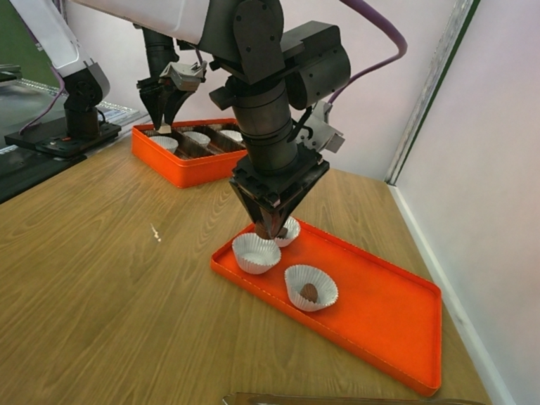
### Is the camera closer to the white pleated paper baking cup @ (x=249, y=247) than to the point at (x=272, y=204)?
no

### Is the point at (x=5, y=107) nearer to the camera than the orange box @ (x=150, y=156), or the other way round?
Looks like the orange box @ (x=150, y=156).

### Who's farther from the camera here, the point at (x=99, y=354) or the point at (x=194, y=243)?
That's the point at (x=194, y=243).

